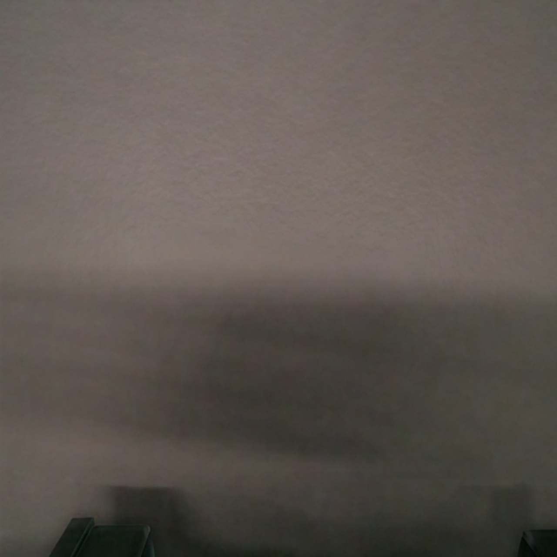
[request] depth from camera for the spot at pixel <474, 144>
(in cm)
[reply] 9.8
[request] Along the viewing direction, how far away is the spot at pixel <89, 9> (cm)?
[reply] 9.7
[request] Depth estimate for the spot at pixel <538, 294>, please. (in cm)
[reply] 9.9
[request] what's the real distance the spot at pixel <68, 15> to the spot at pixel <179, 17>
(in cm)
[reply] 2.4
[request] The spot at pixel <33, 535> is how far from the camera (cm)?
[reply] 10.0
[request] Distance of the spot at pixel <179, 17> from the lens (cm)?
[reply] 9.7
[request] what depth is the spot at pixel <555, 18> at
(in cm)
[reply] 9.8
